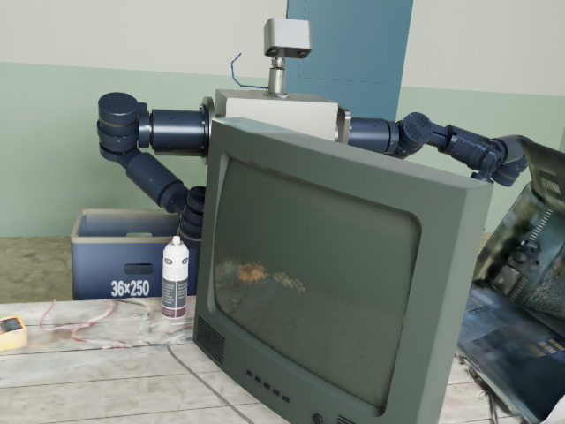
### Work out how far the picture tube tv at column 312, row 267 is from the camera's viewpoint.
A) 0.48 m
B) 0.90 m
B

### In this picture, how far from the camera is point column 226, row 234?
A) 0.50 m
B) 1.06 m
B

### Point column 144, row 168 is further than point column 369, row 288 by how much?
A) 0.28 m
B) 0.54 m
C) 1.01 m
B

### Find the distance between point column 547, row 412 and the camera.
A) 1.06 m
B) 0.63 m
A

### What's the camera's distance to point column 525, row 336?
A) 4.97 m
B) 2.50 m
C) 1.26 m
C

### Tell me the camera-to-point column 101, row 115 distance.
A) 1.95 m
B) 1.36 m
B

